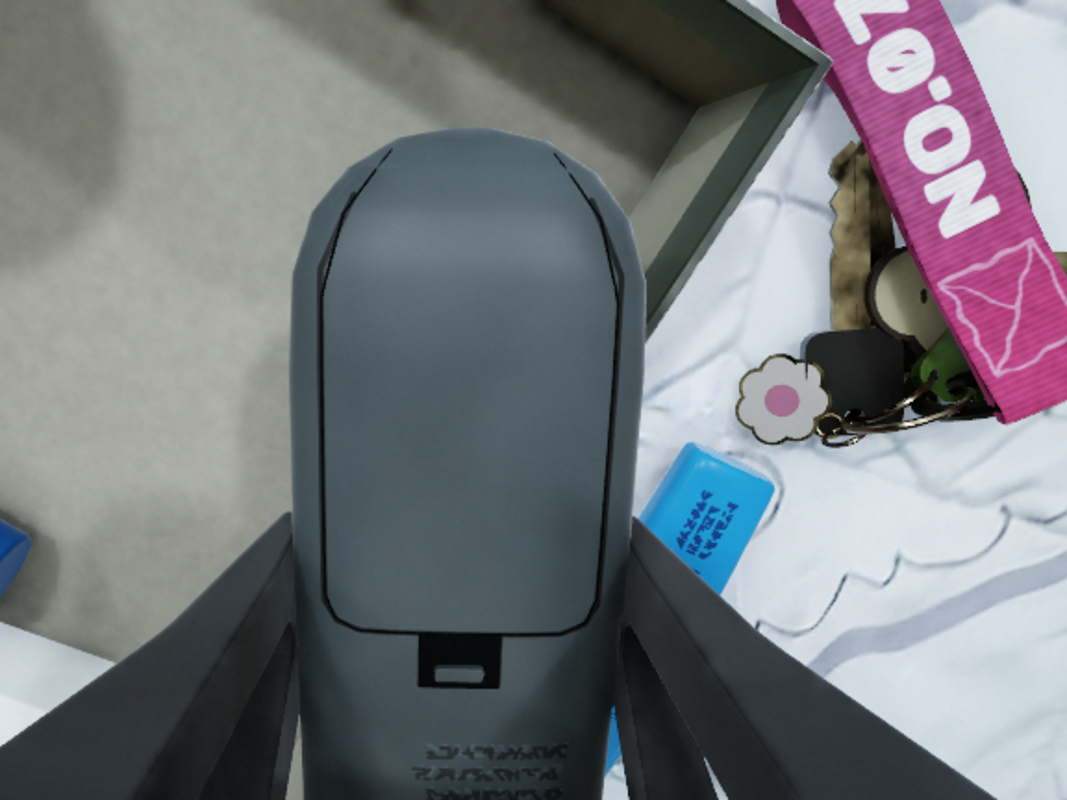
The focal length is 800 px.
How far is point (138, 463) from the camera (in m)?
0.19
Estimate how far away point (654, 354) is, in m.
0.18
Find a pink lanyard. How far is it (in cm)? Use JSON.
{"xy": [995, 334], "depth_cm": 14.6}
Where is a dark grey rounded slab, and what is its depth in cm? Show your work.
Location: (414, 650)
Edges: (291, 463), (636, 463)
Span in pixels = 636 - 291 = 345 px
Physical span ≈ 4.0 cm
Depth = focal length · physical span / span in pixels = 800 · 4.0 / 345 = 9.3 cm
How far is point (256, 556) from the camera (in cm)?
9.3
